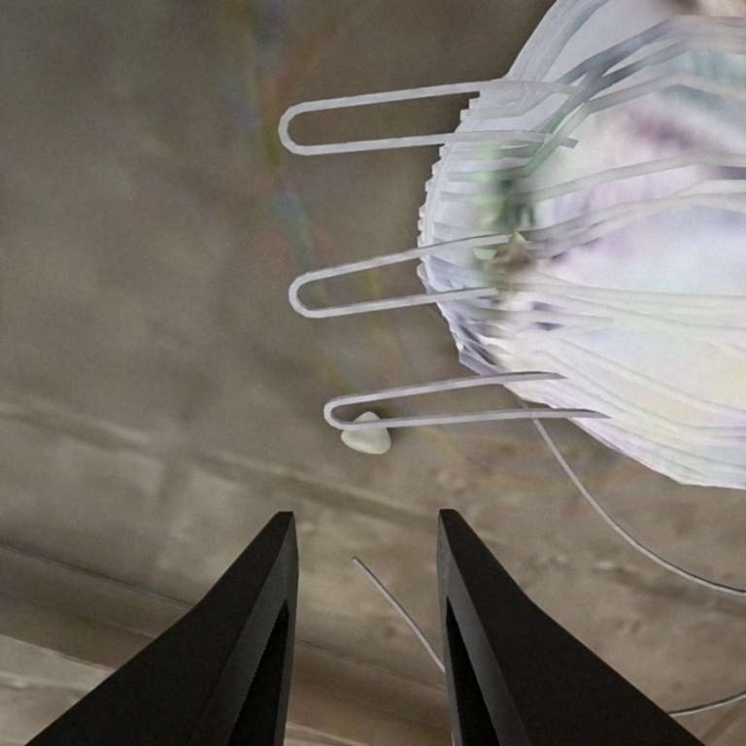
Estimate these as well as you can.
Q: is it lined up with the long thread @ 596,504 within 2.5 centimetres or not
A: Nope.
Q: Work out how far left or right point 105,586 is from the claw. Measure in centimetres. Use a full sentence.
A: I need to move sideways to line up with point 105,586, and the move is 6.4 centimetres to the left.
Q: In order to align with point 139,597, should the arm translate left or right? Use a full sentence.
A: The side of the gripper that point 139,597 is on is the left.
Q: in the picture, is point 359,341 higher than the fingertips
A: Yep.
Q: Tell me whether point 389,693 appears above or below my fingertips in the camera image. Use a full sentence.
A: Point 389,693 appears below the fingertips in the camera image.
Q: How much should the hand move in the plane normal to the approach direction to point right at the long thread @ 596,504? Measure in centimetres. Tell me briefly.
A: Shift 5.2 centimetres to the right and 1.3 centimetres down.
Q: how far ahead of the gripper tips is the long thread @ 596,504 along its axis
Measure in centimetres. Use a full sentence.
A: In the pointing direction, the distance still to close between the jaws and the long thread @ 596,504 is 2.3 centimetres.
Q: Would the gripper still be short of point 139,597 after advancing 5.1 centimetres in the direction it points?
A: Nope.
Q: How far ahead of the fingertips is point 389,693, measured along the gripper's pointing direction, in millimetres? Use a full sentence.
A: Point 389,693 lies ahead of the gripper tips, along the gripper axis, by 19 millimetres.
